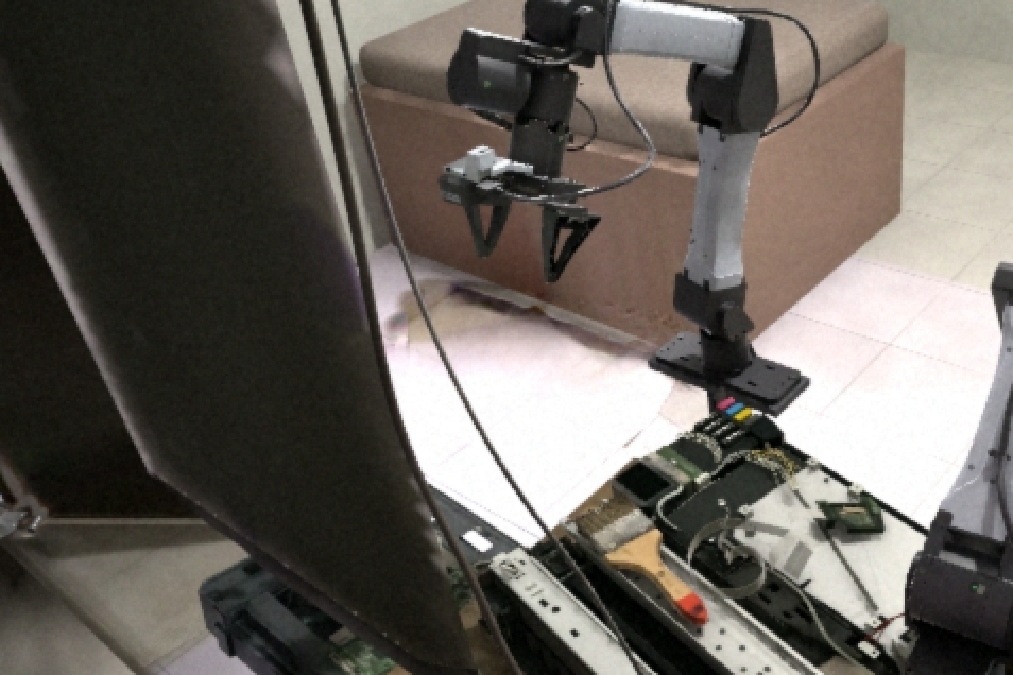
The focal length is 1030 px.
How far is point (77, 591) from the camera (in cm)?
208.3
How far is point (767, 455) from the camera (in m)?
1.131
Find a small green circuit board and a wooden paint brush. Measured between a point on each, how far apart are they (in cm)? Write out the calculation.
Small green circuit board: at (865, 525), depth: about 101.0 cm
Wooden paint brush: at (619, 533), depth: about 103.4 cm
Gap across the image: about 24.2 cm
Depth gap = 103.4 - 101.0 = 2.4 cm
Straight-line distance = sqrt(gap across the image^2 + depth gap^2) = sqrt(24.2^2 + 2.4^2) = 24.3 cm
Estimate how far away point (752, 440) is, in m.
1.142
